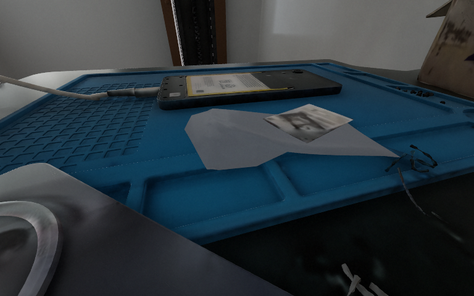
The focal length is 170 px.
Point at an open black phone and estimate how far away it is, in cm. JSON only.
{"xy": [181, 92], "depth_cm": 14.0}
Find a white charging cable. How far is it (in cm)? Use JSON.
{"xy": [92, 97], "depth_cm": 14.2}
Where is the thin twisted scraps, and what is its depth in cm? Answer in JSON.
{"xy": [363, 290], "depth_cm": 4.1}
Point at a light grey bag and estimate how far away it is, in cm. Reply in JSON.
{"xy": [213, 145], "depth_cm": 8.4}
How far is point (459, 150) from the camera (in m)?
0.09
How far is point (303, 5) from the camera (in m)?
1.43
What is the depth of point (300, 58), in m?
1.56
